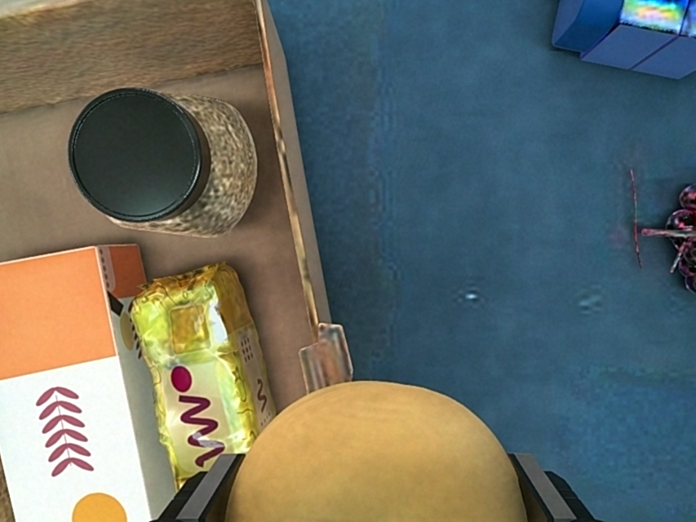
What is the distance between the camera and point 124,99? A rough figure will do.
25cm
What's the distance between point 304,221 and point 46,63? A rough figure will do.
17cm
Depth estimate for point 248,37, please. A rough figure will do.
30cm
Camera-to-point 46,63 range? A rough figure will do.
30cm
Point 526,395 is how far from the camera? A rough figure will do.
34cm
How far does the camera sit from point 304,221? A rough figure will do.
27cm
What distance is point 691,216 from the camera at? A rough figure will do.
31cm
